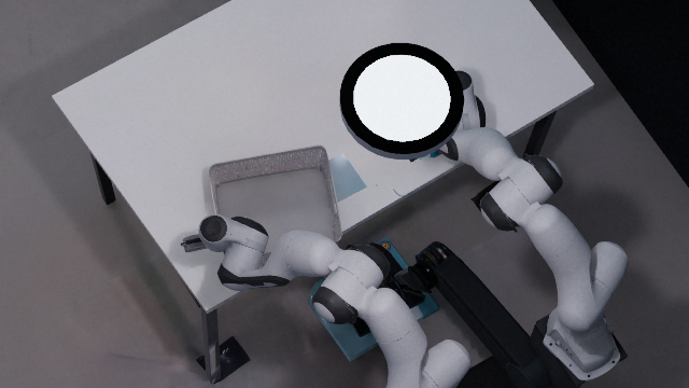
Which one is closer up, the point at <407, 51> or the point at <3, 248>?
point at <407, 51>

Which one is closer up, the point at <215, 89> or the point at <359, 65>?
point at <359, 65>

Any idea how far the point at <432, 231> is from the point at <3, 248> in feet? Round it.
5

